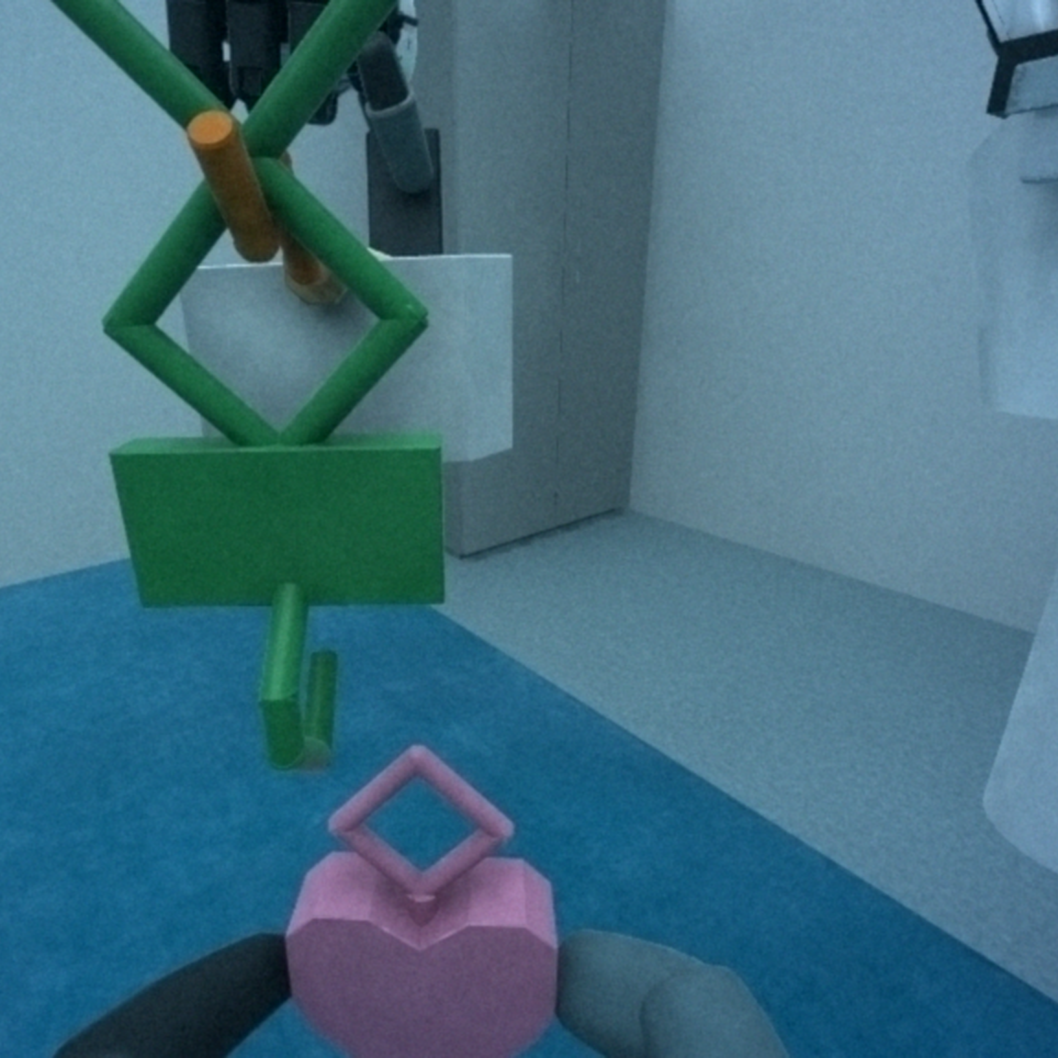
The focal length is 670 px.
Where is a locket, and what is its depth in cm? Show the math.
Position in the image: (474, 998)
Opposite edges: (297, 901), (552, 901)
Apparent size = 552 - 297 = 255 px
True size ~ 4.3 cm
Distance from the camera = focal length * true size / apparent size = 670 * 4.3 / 255 = 11.3 cm
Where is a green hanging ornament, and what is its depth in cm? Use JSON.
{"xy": [349, 537], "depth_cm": 7.0}
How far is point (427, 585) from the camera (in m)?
0.07
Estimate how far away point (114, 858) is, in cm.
31.2
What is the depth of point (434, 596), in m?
0.07
